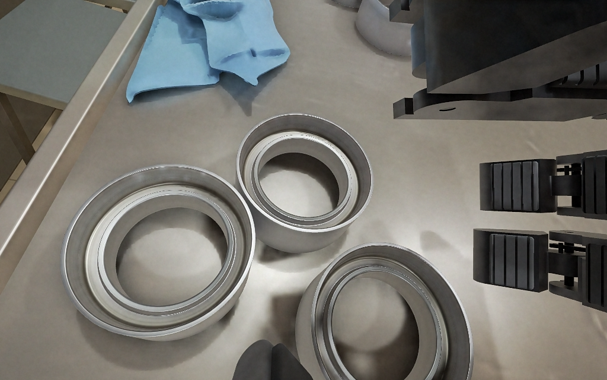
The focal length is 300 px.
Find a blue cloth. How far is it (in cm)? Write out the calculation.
Location: (170, 54)
Endpoints: (140, 53), (278, 33)
Apparent size = sqrt((278 - 140)**2 + (53 - 33)**2) = 139 px
True size ~ 9.7 cm
Distance = focal length * true size / apparent size = 300 * 9.7 / 139 = 20.9 cm
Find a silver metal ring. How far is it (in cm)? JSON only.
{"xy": [409, 276], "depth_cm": 14.6}
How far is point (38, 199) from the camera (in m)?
0.14
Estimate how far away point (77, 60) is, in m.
0.55
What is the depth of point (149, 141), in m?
0.17
